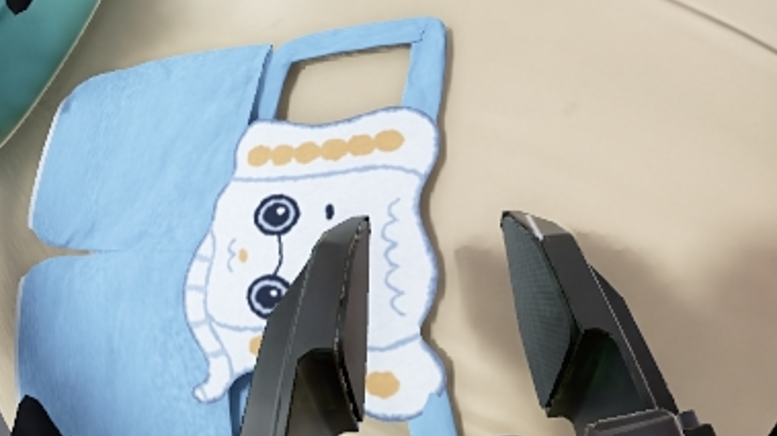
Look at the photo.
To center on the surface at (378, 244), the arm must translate left.
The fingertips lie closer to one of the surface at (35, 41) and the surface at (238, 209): the surface at (238, 209).
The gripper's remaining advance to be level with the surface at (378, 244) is two centimetres.
